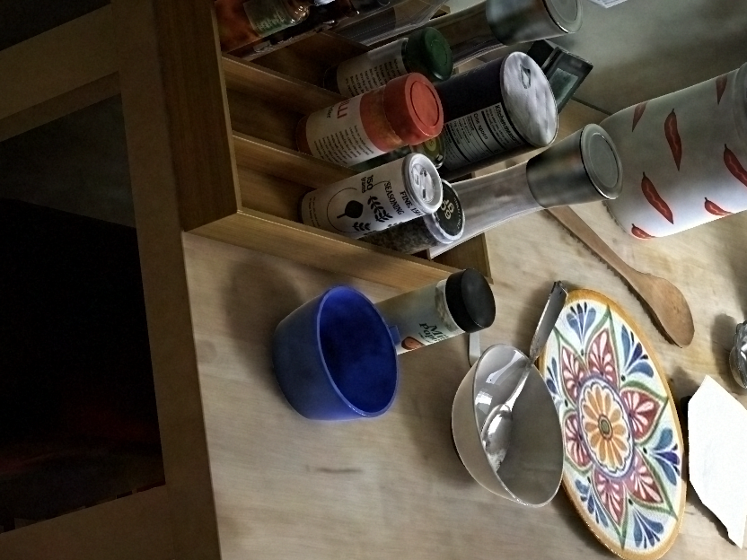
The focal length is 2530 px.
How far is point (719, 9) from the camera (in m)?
2.38
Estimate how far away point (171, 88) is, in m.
1.96
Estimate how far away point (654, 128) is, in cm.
250.5
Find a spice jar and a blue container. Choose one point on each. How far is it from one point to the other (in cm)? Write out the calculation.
Spice jar: at (338, 135), depth ≈ 205.8 cm
Blue container: at (355, 375), depth ≈ 205.0 cm
Offset across the image ≈ 19.5 cm
Depth offset = 205.8 - 205.0 = 0.8 cm
Distance = sqrt(offset across the image^2 + depth offset^2) = sqrt(19.5^2 + 0.8^2) = 19.5 cm
